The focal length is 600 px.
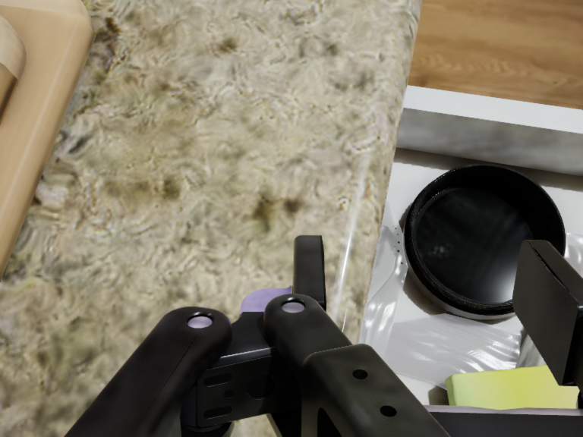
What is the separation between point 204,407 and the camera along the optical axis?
11.5cm

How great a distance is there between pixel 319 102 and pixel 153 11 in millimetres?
106

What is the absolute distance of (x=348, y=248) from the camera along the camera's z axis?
263mm

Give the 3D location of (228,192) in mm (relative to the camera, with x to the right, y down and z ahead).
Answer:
(-29, -12, 277)

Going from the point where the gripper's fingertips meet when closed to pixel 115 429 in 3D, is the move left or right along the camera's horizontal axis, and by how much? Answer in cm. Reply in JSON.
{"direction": "left", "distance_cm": 6.1}

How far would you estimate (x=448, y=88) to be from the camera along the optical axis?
1.25 meters

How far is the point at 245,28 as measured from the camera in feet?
1.01

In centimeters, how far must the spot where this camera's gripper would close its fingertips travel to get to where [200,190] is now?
13.6

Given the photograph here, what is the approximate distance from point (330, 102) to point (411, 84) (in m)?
1.03

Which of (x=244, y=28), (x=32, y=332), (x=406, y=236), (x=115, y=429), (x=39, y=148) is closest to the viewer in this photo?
(x=115, y=429)

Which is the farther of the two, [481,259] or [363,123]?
[481,259]

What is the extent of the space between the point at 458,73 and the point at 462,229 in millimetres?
962

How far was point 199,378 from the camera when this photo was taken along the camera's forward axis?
113 mm

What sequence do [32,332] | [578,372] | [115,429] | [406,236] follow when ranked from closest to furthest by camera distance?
1. [115,429]
2. [578,372]
3. [32,332]
4. [406,236]

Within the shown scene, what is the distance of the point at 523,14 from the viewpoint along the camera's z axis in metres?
1.30

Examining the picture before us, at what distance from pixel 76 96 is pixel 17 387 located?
143mm

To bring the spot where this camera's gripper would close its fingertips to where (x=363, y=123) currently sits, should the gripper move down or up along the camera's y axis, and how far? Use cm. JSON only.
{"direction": "up", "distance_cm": 5.8}

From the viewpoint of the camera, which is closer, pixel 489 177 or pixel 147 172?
pixel 147 172

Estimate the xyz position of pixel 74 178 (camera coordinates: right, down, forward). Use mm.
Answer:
(-104, -19, 287)

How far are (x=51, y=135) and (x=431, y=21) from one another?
46.34 inches

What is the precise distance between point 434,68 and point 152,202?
1.10 metres

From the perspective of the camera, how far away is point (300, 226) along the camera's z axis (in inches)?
10.54

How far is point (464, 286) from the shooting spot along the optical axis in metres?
0.37

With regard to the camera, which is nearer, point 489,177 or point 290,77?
point 290,77

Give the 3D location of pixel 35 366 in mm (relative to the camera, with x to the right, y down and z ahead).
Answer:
(-110, 64, 256)

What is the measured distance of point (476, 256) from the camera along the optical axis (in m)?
0.38

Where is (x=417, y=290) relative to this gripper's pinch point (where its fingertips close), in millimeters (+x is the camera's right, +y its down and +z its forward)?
(44, 33, 208)
